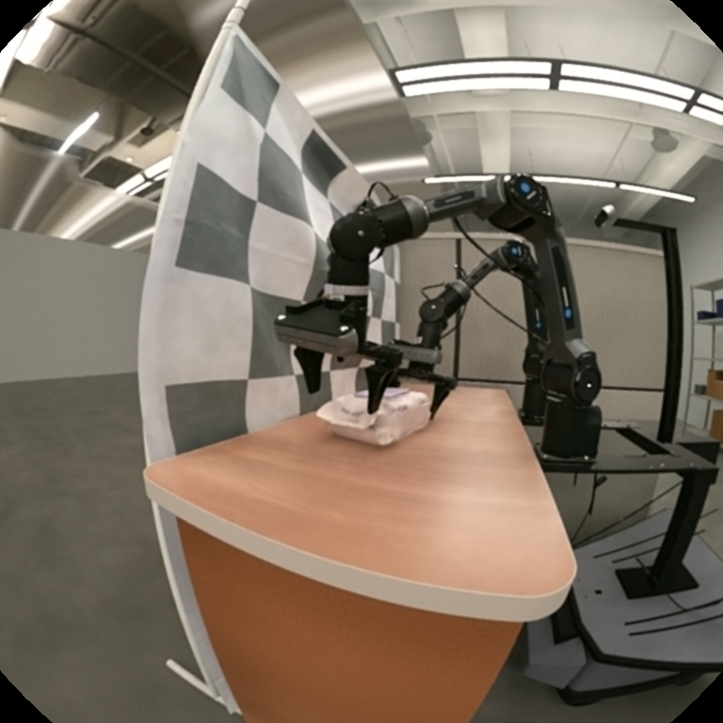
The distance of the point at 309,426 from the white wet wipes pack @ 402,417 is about 0.179 m.
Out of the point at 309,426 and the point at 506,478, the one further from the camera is the point at 309,426.
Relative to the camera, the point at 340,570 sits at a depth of 0.206 m.
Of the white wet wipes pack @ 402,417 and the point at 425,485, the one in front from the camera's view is the point at 425,485.
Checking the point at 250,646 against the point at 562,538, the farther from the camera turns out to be the point at 250,646.
